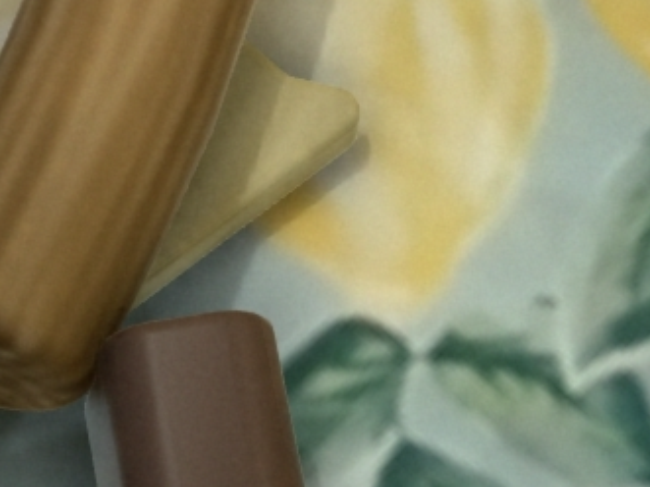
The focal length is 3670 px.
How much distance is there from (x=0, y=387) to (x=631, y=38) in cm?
12.0

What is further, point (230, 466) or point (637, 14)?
point (637, 14)

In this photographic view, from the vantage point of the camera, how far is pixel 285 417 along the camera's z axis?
51.4 cm

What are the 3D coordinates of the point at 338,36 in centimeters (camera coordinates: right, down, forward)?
(0.2, -3.2, 57.6)

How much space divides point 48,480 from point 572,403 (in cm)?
7.9

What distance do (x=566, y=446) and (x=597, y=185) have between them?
44 millimetres

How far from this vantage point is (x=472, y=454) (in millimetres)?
548

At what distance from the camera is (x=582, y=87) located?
0.574 m

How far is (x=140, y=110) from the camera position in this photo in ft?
1.724

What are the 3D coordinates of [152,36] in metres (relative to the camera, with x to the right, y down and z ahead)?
(-0.025, -0.030, 0.529)

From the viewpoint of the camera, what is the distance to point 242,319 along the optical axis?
0.516 metres

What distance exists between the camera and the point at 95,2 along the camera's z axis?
530 millimetres

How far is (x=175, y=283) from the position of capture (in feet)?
1.830

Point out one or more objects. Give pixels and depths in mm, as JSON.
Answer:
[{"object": "small brown block", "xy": [197, 389], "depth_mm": 511}, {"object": "brown wooden utensil", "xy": [18, 281], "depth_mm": 511}]

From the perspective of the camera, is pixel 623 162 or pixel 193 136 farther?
pixel 623 162

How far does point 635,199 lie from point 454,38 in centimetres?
3.9

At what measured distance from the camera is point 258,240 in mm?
561

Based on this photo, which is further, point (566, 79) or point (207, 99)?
point (566, 79)
